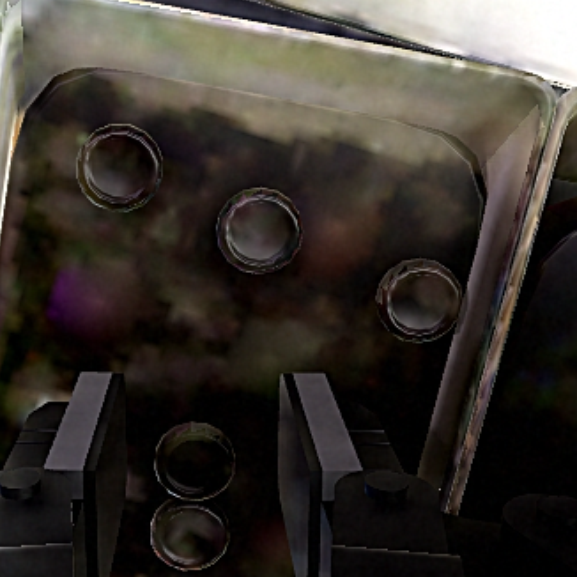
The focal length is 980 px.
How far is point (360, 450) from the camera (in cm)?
13.6
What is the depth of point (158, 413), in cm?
17.0
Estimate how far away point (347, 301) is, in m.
0.16
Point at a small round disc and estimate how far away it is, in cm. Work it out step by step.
Position in the image: (204, 464)
Opposite edges: (156, 455), (235, 467)
Span in the image = sqrt((235 - 156)^2 + (467 - 455)^2) = 80 px
Actual span: about 1.4 cm
Distance = focal length * actual span / span in the image = 980 * 1.4 / 80 = 17.1 cm
